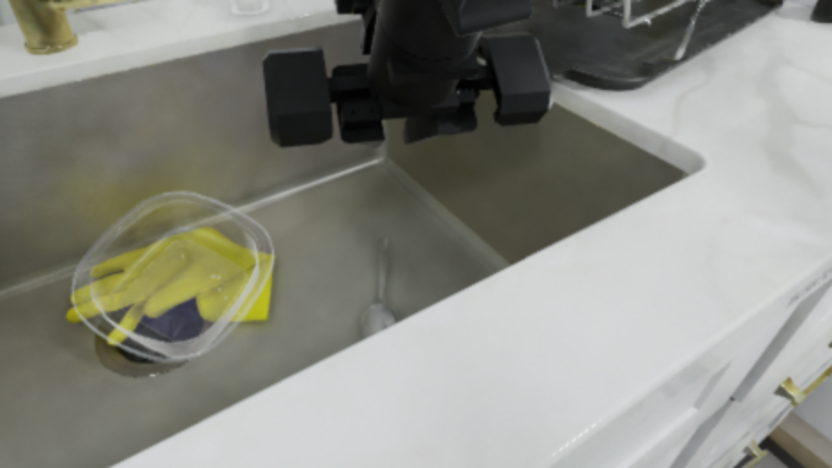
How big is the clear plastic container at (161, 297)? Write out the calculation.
Physical size ≈ 17.2 cm
Edge pixels: (122, 349), (220, 203)
Apparent size = √((220 − 122)² + (349 − 203)²) = 176 px
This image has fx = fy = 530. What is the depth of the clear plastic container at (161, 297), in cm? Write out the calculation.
Distance = focal length × physical size ÷ apparent size = 530 × 17.2 ÷ 176 = 51.8 cm
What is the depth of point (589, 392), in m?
0.218
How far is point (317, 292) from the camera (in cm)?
57.5
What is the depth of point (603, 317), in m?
0.249
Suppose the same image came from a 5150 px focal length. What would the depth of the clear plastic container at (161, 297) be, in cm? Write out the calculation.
Distance = focal length × physical size ÷ apparent size = 5150 × 17.2 ÷ 176 = 503.3 cm
